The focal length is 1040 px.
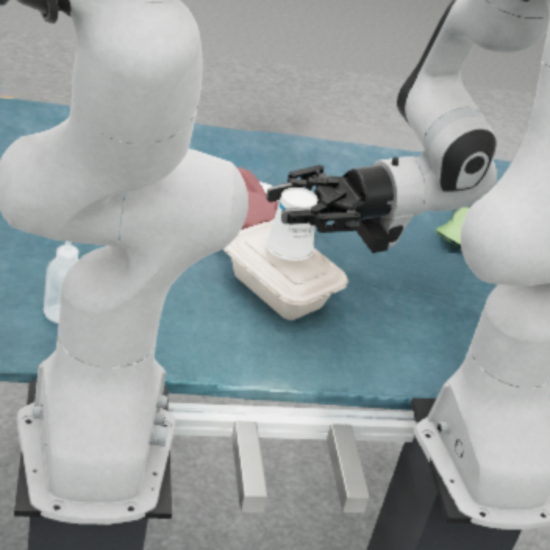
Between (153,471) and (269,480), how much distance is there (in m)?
1.053

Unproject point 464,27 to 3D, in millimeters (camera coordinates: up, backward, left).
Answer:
(320, -1323, -245)

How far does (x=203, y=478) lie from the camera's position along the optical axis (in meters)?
2.224

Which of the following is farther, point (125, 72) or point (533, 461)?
point (533, 461)

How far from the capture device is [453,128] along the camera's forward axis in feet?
4.697

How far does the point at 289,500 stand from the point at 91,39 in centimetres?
155.2

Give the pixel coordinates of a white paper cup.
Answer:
(292, 246)

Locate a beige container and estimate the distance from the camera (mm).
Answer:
(261, 291), 1514 mm

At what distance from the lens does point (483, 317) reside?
1262 millimetres

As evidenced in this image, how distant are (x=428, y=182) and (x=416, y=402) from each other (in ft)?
1.045

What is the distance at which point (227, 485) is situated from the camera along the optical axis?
2.222 m

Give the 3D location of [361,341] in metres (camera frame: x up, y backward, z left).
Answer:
(-0.095, -1.497, -0.125)

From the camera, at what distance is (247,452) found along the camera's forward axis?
1338 mm

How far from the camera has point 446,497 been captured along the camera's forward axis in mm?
1277

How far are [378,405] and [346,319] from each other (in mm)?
156

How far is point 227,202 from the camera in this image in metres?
1.058

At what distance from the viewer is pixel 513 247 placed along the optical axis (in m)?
1.101

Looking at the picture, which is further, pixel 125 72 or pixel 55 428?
pixel 55 428

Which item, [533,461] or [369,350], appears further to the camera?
[369,350]
